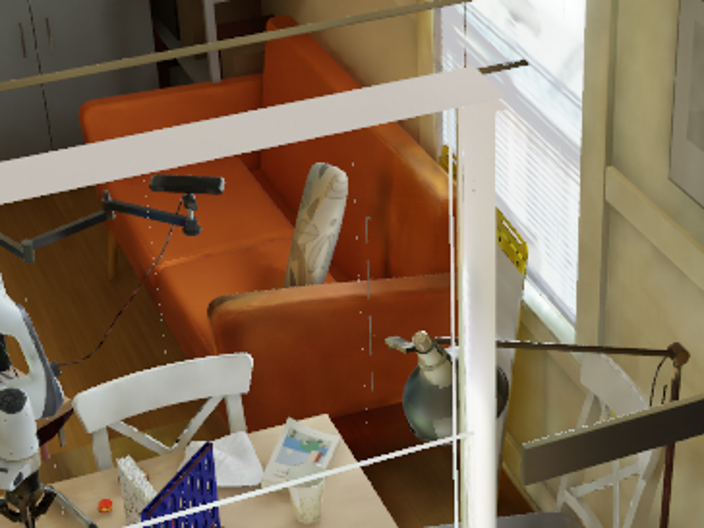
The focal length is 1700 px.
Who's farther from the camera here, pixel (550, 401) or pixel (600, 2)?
Pixel (550, 401).
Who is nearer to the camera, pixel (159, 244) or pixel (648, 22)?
Pixel (648, 22).
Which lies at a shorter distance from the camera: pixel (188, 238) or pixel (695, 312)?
Pixel (695, 312).
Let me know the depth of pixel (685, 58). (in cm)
349 cm.
